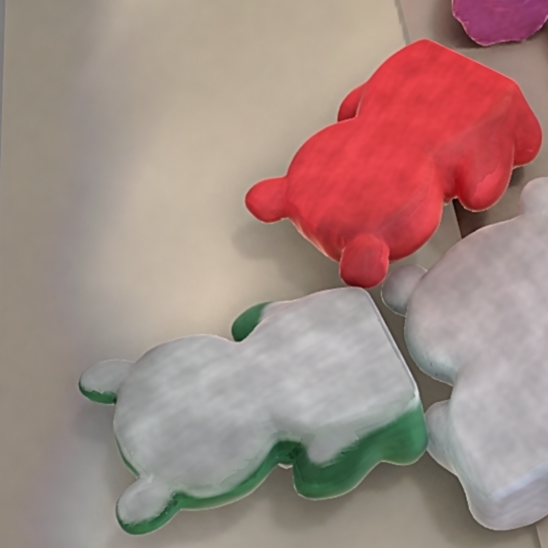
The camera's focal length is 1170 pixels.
Q1. Measure the surface at (280, 385) to the surface at (154, 402), straight line. Reply in plain English.
A1. The real-world distance between the surface at (280, 385) and the surface at (154, 402) is approximately 2.1 cm.

Q2. what is distance of the surface at (406, 47) to the camera
Reply in plain English.
A2. The camera sees the surface at (406, 47) at a depth of 23.5 cm.

Q3. Work out how far the surface at (406, 47) is from the surface at (428, 185). Reply in plain English.
A3. In the real scene, the surface at (406, 47) and the surface at (428, 185) are separated by 3.9 cm, point to point.

Q4. camera to the surface at (244, 407) distance pls
Reply in plain English.
A4. The range from the camera to the surface at (244, 407) is 19.3 cm.

Q5. Where along the depth axis is the surface at (428, 185), counting from the camera? Reply in plain English.
A5. Looking through the camera, the surface at (428, 185) is about 21.1 cm away.

Q6. i need the depth for the surface at (280, 385)
Reply in plain English.
A6. The photo places the surface at (280, 385) at a depth of 19.4 cm.

Q7. Please give distance of the surface at (134, 431) from the surface at (244, 407). Reply in plain English.
A7. The surface at (134, 431) and the surface at (244, 407) sit about 1.9 cm from each other.

